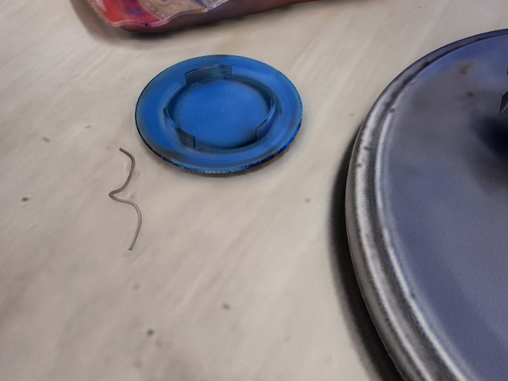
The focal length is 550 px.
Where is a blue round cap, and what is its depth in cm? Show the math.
Position in the image: (246, 99)
Endpoints: (135, 113), (303, 113)
Apparent span = 303 − 135 = 168 px
Actual span ≈ 6.1 cm
Depth = focal length × actual span ÷ apparent span = 550 × 6.1 ÷ 168 = 20.0 cm
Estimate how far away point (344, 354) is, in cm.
14.6
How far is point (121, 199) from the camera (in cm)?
17.7
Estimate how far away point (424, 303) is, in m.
0.138
